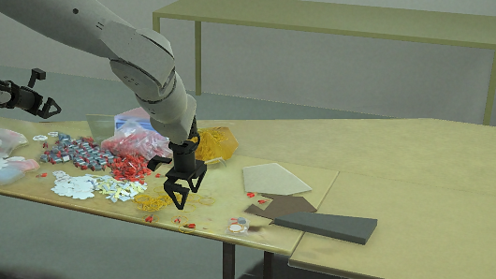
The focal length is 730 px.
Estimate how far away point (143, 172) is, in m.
2.272
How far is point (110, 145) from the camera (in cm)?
243.6
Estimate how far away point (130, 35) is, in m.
1.370
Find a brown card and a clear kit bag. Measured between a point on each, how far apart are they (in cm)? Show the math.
Brown card: pixel (274, 211), depth ≈ 205.9 cm
Clear kit bag: pixel (234, 224), depth ≈ 196.8 cm
Offset in the image plane ≈ 12.0 cm
Depth offset = 205.9 - 196.8 = 9.1 cm
Distance = √(offset in the image plane² + depth offset²) = √(12.0² + 9.1²) = 15.1 cm
